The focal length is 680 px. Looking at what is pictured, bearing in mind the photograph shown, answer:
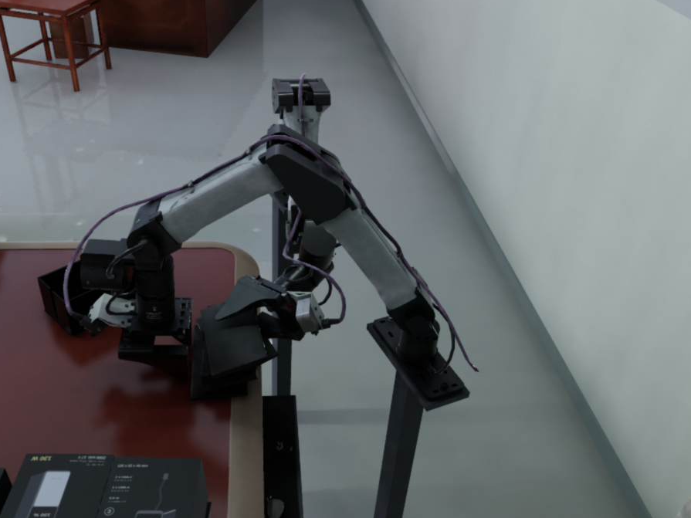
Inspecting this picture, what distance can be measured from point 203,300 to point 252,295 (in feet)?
0.645

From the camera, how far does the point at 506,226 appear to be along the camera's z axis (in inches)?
107.84

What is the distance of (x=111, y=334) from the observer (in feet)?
3.860

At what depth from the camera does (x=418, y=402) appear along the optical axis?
47.14 inches

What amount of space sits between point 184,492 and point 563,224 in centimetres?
177.8

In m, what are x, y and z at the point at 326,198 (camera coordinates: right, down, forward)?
(-0.025, -0.081, 0.910)

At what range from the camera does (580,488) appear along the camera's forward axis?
1923 mm

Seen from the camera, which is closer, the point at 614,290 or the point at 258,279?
the point at 258,279

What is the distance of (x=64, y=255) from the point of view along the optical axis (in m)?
1.351

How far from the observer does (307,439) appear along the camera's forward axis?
6.568 feet

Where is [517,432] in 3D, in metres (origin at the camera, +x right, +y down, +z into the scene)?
(0.527, 0.531, 2.075)

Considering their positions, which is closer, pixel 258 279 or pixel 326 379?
pixel 258 279

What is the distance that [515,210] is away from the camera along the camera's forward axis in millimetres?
2643

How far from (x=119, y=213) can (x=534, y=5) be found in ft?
6.069

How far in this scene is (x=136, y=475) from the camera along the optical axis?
780 mm

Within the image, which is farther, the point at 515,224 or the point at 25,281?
the point at 515,224

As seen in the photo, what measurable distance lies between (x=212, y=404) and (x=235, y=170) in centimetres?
38.1
